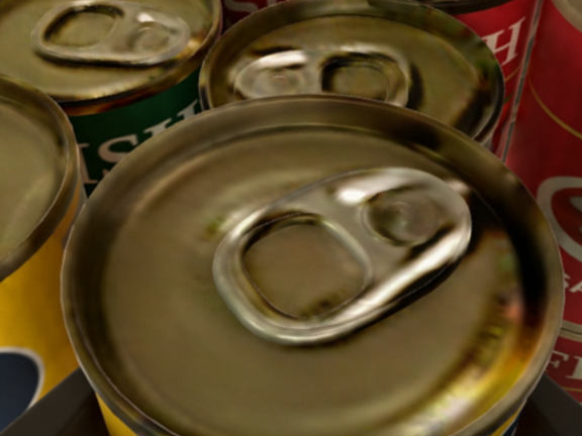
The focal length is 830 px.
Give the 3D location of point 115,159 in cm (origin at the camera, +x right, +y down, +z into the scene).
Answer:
(-3.2, -1.1, 15.1)

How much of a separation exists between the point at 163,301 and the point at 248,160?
0.078 ft

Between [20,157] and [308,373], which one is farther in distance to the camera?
[20,157]

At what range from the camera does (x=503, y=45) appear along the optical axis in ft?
0.565

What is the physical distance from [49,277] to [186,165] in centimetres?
2.9

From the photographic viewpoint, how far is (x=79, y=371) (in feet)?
0.338

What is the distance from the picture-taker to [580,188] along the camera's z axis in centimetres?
17.6

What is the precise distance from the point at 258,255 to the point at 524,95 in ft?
0.369

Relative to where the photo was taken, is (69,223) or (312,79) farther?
(312,79)

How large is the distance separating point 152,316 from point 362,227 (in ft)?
0.084

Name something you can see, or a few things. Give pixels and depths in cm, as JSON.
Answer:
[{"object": "meat tin", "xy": [330, 292], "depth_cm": 8.9}]

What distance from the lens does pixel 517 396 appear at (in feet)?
0.249

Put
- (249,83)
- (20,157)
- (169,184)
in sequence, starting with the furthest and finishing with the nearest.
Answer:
(249,83) > (20,157) > (169,184)

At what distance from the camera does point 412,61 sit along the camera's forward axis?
153 millimetres

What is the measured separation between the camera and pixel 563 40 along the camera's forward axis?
0.162m

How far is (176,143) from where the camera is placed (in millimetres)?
103

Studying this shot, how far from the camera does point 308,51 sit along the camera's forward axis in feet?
0.502

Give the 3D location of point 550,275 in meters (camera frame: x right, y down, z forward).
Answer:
(0.027, 0.006, 0.087)
